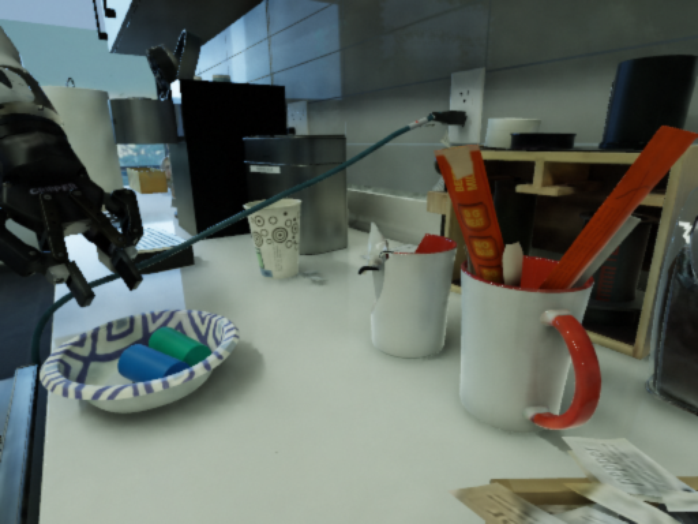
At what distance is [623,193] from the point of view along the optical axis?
217 millimetres

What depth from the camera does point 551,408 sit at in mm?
294

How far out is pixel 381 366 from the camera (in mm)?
389

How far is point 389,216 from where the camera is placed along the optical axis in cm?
88.0

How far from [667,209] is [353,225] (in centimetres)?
69.8

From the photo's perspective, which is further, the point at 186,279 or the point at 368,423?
the point at 186,279

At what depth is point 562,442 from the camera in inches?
11.35

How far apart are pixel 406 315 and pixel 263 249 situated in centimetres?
30.6

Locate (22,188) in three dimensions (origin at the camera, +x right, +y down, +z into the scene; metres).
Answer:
(-0.289, -0.064, 0.361)

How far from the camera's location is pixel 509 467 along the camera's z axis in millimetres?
267

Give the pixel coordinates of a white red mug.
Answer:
[402, 319]

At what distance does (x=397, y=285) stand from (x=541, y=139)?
0.232 metres

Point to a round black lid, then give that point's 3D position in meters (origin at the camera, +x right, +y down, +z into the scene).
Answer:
[563,142], at (0.230, -0.128, 0.438)

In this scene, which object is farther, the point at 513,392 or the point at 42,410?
the point at 42,410

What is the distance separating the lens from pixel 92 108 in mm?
951

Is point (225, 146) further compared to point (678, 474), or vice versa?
point (225, 146)

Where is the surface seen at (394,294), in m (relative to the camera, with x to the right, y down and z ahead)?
(0.043, 0.030, 0.381)

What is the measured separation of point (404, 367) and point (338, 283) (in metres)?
0.252

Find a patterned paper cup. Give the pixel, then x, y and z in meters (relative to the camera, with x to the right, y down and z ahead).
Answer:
(270, 249), at (-0.118, -0.019, 0.614)

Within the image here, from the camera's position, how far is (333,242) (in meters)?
0.793
